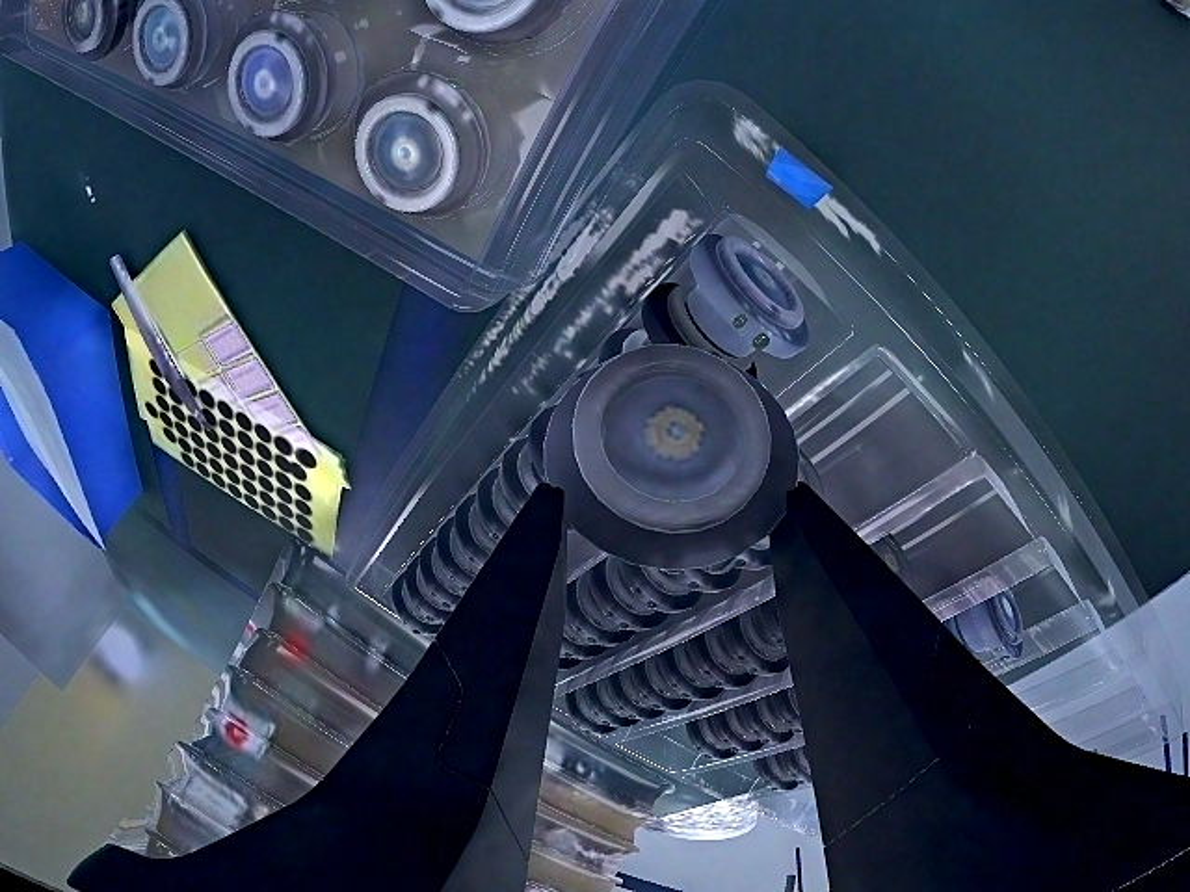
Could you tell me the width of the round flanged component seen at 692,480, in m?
It measures about 0.038 m.
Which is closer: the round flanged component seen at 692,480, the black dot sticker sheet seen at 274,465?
The round flanged component is closest.
